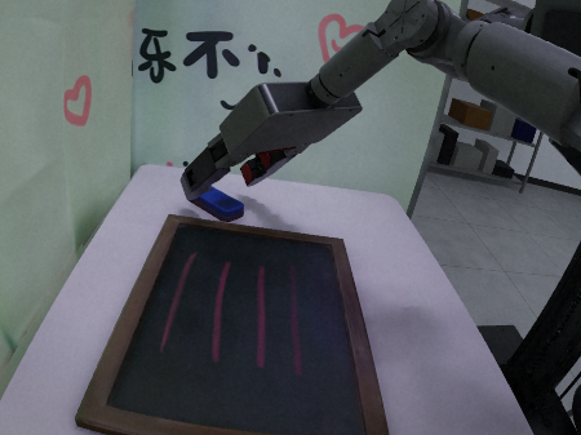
The surface at (195, 394) closer than the brown framed black chalkboard at (280, 301)?
(A) Yes
(B) No
A
Of the surface at (462, 360) and the surface at (21, 426), which lies nearer to the camera?
(A) the surface at (462, 360)
(B) the surface at (21, 426)
B
The surface at (49, 369) vs the surface at (368, 310): is the first one nearer the camera?
(A) Yes
(B) No
A
Which is farther from the spot the photo was taken from, the surface at (567, 118) or the surface at (31, 408)?
(A) the surface at (31, 408)
(B) the surface at (567, 118)
A
